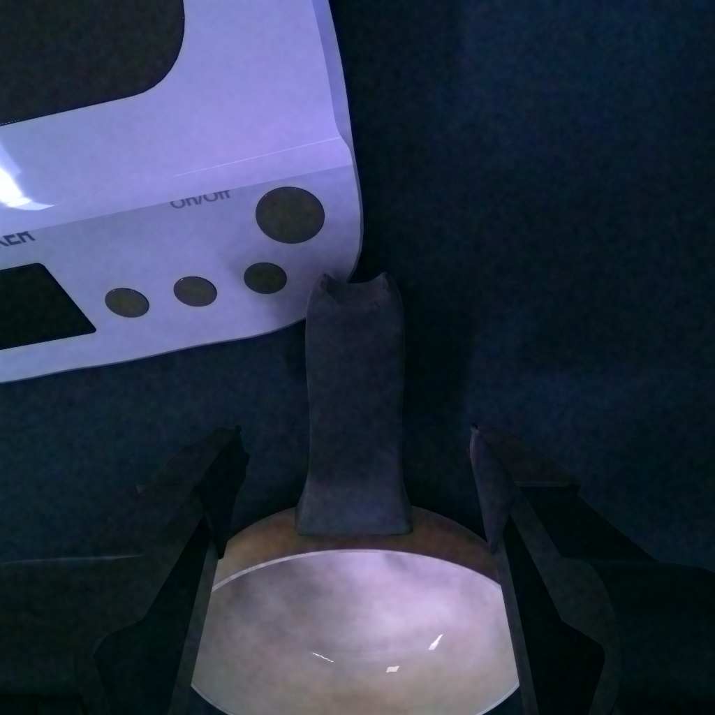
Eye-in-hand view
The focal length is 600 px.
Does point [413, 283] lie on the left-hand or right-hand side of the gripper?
Right.

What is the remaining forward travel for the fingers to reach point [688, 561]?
4 centimetres.

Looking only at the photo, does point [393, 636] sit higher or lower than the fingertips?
Point [393, 636] is lower in the photo.

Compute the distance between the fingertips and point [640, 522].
12 centimetres.

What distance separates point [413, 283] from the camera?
15 centimetres.

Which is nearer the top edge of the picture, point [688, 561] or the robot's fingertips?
The robot's fingertips are nearer the top of the picture than point [688, 561].

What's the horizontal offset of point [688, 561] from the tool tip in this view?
Right by 12 centimetres.

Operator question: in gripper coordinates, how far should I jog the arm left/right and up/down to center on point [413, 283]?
Right by 1 centimetre, up by 4 centimetres.

